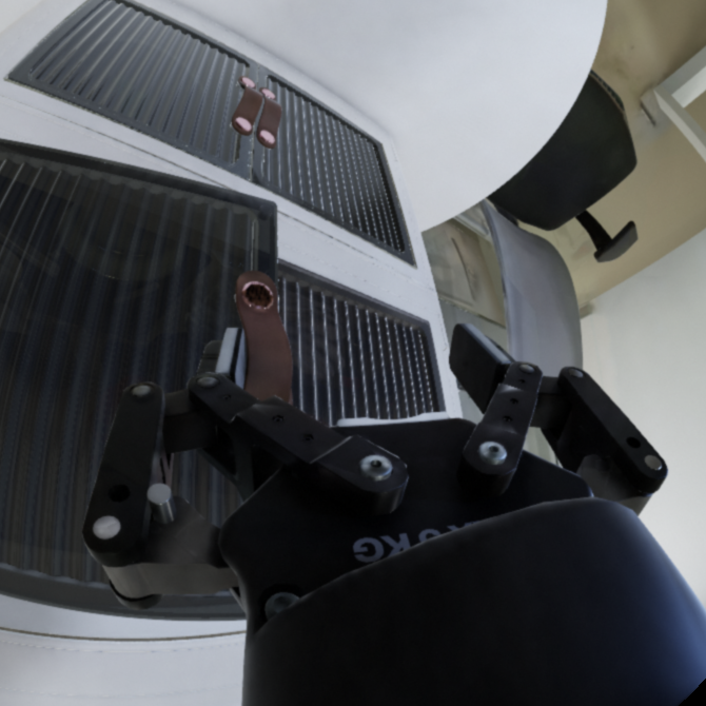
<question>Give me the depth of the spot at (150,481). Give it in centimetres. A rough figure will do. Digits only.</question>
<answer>7</answer>
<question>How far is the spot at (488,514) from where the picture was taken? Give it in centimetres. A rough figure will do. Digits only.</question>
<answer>8</answer>
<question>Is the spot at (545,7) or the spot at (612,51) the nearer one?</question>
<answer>spot at (545,7)</answer>
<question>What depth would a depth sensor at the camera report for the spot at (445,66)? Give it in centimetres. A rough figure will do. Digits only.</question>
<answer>41</answer>
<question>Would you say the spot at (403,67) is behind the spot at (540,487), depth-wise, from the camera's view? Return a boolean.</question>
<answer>True</answer>
